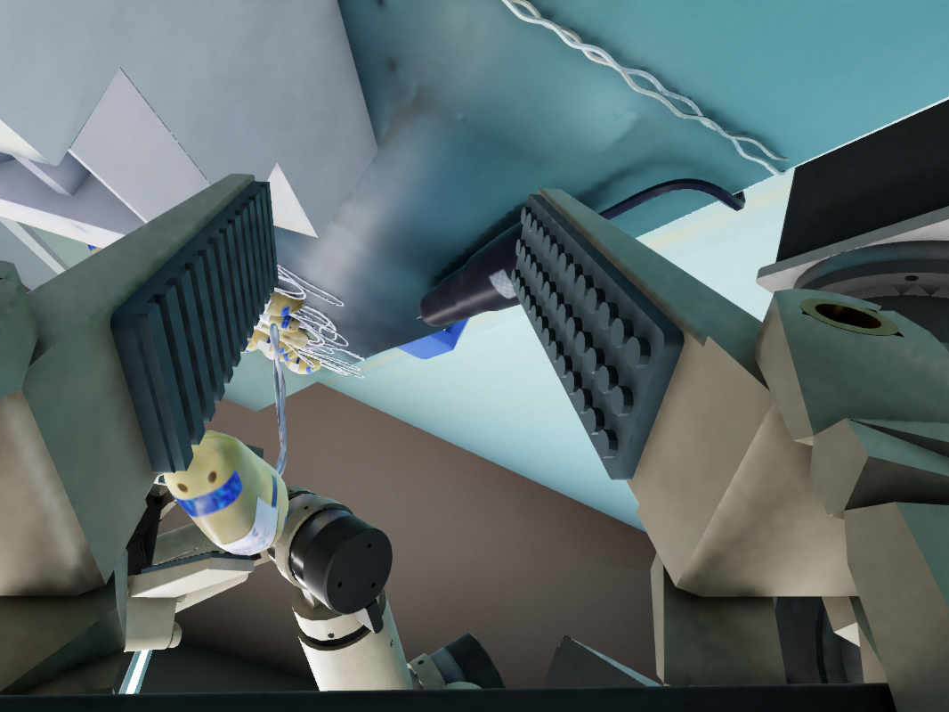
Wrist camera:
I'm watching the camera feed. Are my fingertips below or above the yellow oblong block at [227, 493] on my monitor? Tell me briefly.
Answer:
In the photo, the fingertips are above the yellow oblong block at [227, 493].
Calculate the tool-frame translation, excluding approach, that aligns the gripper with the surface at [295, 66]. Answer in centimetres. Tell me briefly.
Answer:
Move the gripper 4.2 centimetres left and 2.5 centimetres up.
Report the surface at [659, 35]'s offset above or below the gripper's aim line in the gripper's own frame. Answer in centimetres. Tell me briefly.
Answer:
Move the gripper 3.5 centimetres up.
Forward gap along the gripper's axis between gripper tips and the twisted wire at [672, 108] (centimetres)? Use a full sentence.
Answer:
The approach depth from the fingertips to the twisted wire at [672, 108] is about 12.4 centimetres.
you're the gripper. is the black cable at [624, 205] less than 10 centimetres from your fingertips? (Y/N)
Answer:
N
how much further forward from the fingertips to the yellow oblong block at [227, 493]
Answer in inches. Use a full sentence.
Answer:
Looking down the gripper's axis, the fingertips are behind the yellow oblong block at [227, 493] by 1.4 inches.
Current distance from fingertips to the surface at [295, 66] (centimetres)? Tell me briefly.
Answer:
The surface at [295, 66] lies roughly 16.3 centimetres from the fingertips.
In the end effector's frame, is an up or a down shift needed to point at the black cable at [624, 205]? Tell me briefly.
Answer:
You'd move down.
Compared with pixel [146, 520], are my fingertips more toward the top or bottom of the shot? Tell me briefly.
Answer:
The fingertips are nearer the top of the shot than pixel [146, 520].
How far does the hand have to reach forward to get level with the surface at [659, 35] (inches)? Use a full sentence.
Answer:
Along where the gripper points, the separation between its tips and the surface at [659, 35] is 4.8 inches.
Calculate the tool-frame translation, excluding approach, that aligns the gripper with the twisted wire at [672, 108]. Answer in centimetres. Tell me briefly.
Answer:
Move the gripper 11.2 centimetres right and 1.1 centimetres up.
